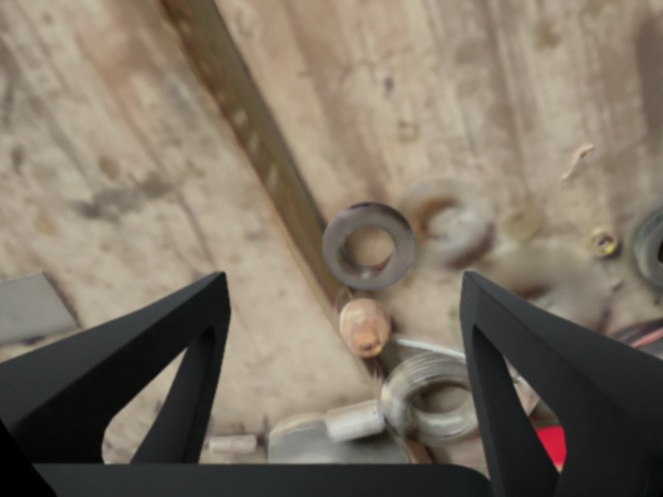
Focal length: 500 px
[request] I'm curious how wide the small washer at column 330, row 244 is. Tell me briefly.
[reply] Something like 2.9 centimeters.
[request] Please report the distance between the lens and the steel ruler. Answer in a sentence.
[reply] I'd say 17.7 centimeters.
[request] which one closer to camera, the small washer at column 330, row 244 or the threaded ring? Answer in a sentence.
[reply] The small washer is nearer.
